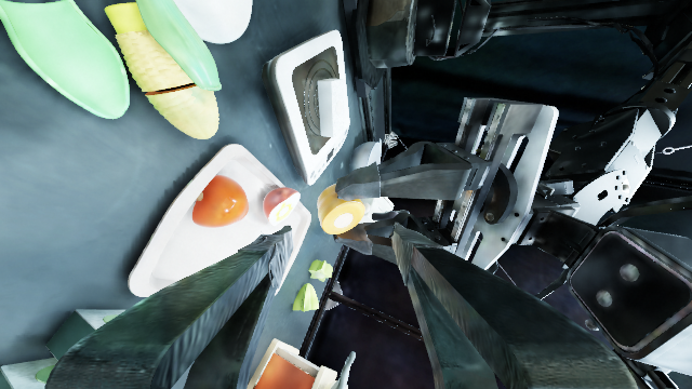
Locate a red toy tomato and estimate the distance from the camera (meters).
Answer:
[208,211], 0.185 meters

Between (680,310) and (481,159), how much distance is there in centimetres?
9.2

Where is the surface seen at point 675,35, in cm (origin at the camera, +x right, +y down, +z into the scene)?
(42.6, -20.6, 26.7)

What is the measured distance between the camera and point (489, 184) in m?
0.135

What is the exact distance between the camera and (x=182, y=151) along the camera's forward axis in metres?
0.173

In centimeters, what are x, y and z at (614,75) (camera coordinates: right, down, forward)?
(57.1, -25.4, 44.0)

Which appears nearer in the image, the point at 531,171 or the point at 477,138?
the point at 531,171

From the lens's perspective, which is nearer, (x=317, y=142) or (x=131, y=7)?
(x=131, y=7)

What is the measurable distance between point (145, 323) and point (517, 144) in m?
0.186

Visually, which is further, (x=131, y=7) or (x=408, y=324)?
(x=408, y=324)

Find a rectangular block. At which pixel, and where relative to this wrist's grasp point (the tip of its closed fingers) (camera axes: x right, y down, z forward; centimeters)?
(330,98), offset (-1.8, -14.3, 15.1)

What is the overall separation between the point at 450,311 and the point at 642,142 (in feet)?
0.941

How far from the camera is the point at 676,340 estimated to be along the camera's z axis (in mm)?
78

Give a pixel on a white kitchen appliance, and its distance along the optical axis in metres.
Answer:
[308, 153], 0.284 metres

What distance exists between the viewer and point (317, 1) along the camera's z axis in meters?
0.280

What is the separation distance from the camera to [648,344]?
3.31 inches

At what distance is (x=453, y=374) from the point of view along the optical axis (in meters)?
0.067

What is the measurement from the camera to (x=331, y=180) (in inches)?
17.80

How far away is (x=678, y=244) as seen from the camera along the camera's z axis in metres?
0.090

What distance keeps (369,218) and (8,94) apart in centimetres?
37.3
